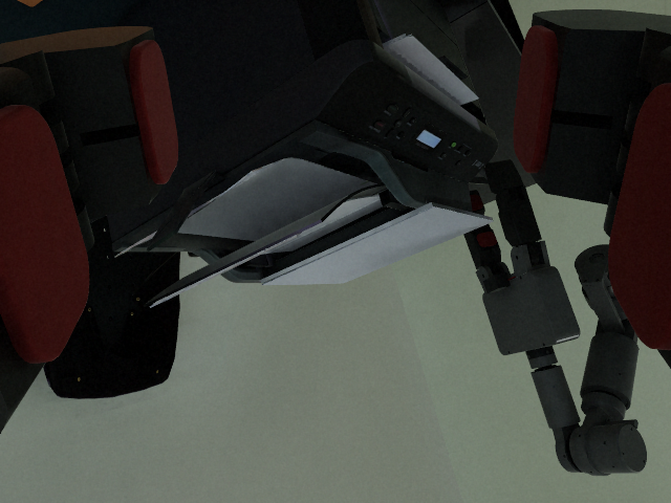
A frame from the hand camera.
In this image, the depth of point x=177, y=118 is roughly 59.7cm.
Between point x=39, y=308 and point x=37, y=58, the object deeper in the scene is point x=37, y=58.
The distance from the camera to point x=267, y=277 minus the distance to point x=100, y=204 comes out to 68.6cm.
Weighing point x=613, y=402 against point x=666, y=55 for camera distance, the nearer is point x=666, y=55.
The distance of the white sheet located at x=339, y=220 from point x=666, y=55 is about 67.4cm.
In this image, the depth of the white sheet located at x=339, y=220 is roughly 75.2cm.
Point x=100, y=204 and point x=39, y=308 sit about 6.0cm from each other.
